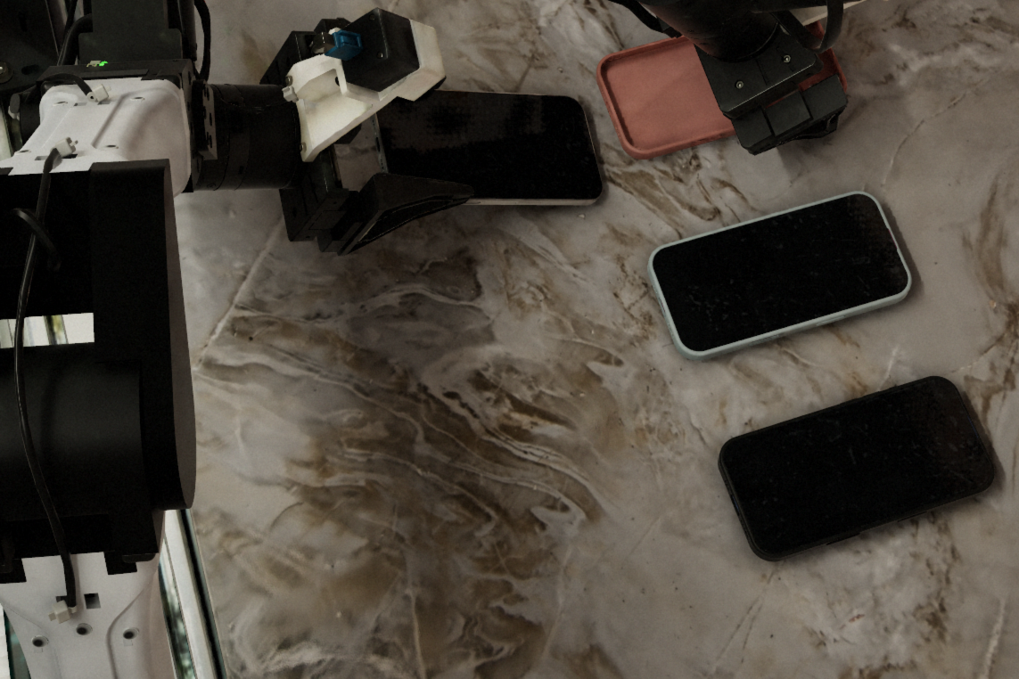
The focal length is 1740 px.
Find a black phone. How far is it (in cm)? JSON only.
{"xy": [811, 464], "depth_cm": 99.2}
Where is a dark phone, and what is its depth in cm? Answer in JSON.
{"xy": [720, 289], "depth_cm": 103.5}
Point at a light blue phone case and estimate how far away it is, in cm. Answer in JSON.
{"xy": [833, 317], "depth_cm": 103.1}
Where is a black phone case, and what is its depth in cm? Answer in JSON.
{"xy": [722, 465], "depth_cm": 98.9}
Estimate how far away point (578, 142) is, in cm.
106.7
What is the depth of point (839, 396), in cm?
102.3
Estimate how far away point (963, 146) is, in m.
1.100
